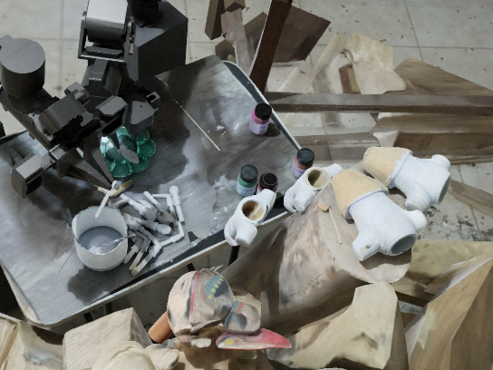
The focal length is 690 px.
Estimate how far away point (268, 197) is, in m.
1.15
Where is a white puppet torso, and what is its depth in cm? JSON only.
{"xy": [247, 219], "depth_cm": 111.0}
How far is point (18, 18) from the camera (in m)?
2.32
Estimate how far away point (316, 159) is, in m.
2.18
